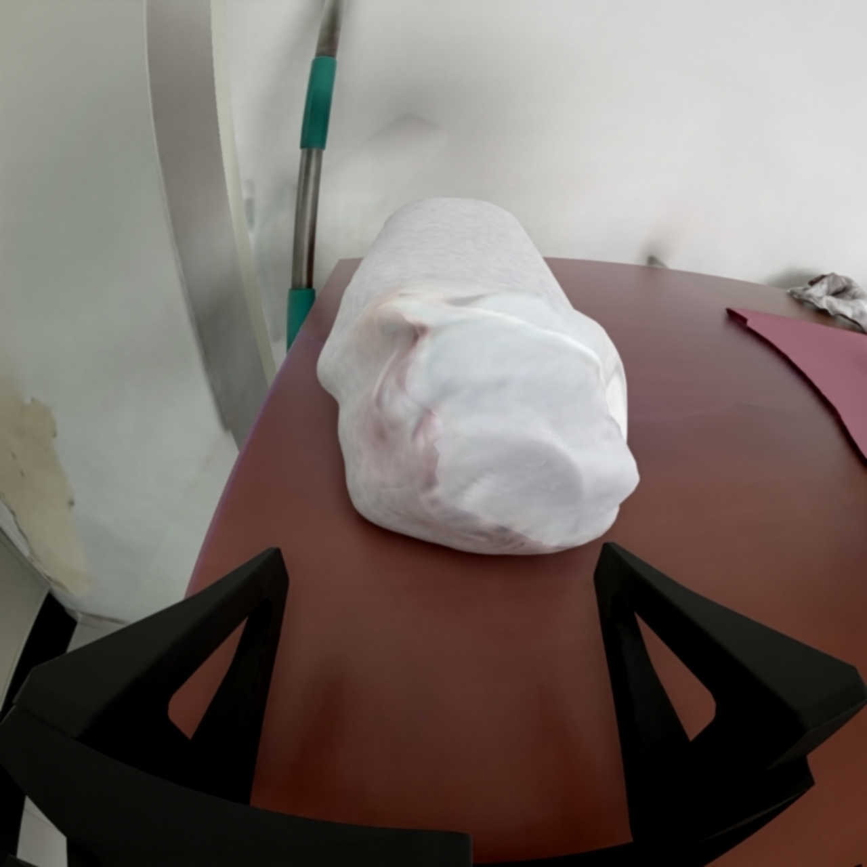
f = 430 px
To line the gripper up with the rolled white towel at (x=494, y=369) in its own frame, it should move 0.015 meters right and 0.045 meters up.
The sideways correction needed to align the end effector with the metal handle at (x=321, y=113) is 0.117 meters left.
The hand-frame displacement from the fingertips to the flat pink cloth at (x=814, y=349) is 0.378 meters right, 0.019 meters up and 0.236 meters forward.
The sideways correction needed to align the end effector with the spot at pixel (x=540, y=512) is 0.029 meters right.
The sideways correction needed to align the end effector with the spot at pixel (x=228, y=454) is 0.252 meters left.
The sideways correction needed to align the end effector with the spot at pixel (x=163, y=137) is 0.239 meters left.
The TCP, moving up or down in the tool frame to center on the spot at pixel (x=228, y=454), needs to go 0.153 meters down.
